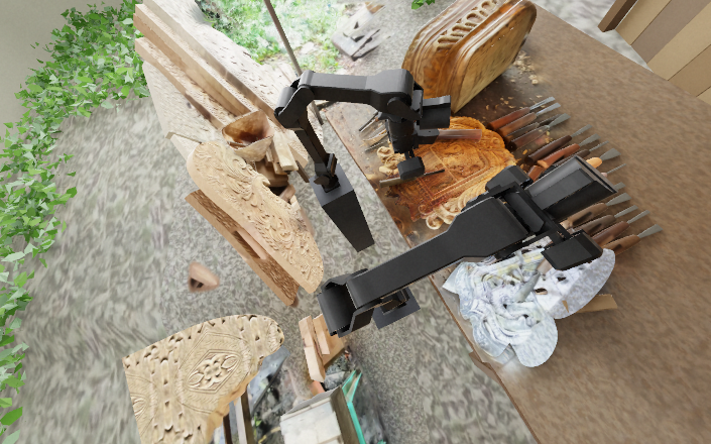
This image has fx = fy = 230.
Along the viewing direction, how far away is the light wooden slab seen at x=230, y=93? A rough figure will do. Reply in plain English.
Its depth is about 67 inches.
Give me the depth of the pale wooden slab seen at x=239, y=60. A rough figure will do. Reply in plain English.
The camera is 72 inches from the pale wooden slab seen at x=239, y=60.
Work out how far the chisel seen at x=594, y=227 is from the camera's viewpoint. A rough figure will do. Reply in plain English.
It's roughly 26 inches from the lens.
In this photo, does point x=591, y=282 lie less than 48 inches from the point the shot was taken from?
Yes.
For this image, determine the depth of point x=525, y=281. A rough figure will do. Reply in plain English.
25 inches or so.
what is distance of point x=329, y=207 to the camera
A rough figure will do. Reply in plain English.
It's about 35 inches away.
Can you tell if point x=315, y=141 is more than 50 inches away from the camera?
No.
